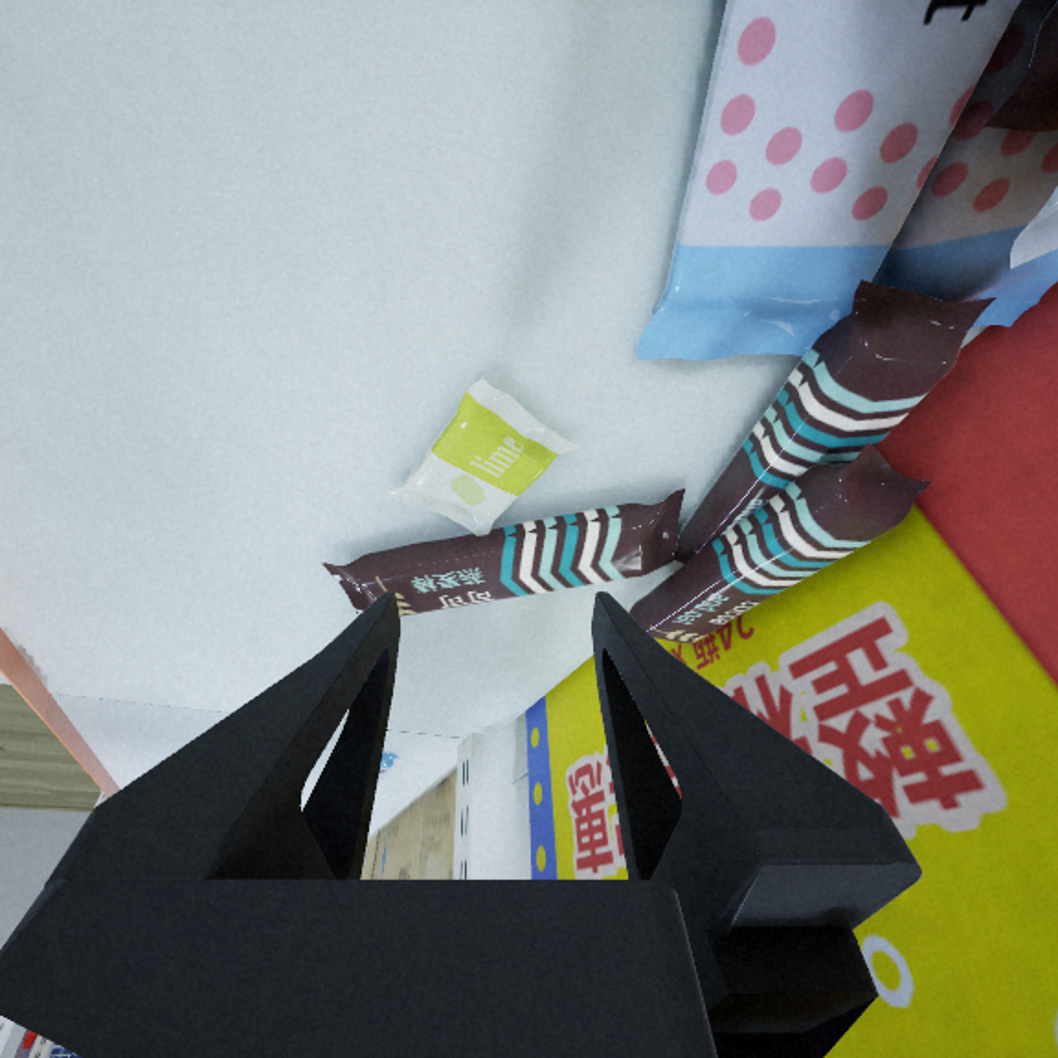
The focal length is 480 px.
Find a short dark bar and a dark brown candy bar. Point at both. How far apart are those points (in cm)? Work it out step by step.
Short dark bar: at (831, 421), depth ≈ 12.8 cm
Dark brown candy bar: at (509, 550), depth ≈ 18.1 cm
Gap across the image ≈ 9.2 cm
Depth gap = 18.1 - 12.8 = 5.3 cm
Distance = √(gap across the image² + depth gap²) = √(9.2² + 5.3²) = 10.6 cm
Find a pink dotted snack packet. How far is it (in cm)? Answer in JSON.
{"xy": [844, 169], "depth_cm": 9.4}
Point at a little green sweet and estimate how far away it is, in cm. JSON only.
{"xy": [449, 480], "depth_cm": 16.2}
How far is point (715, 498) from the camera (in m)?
0.167
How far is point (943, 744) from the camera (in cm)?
12.0
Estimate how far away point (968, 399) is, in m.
0.134
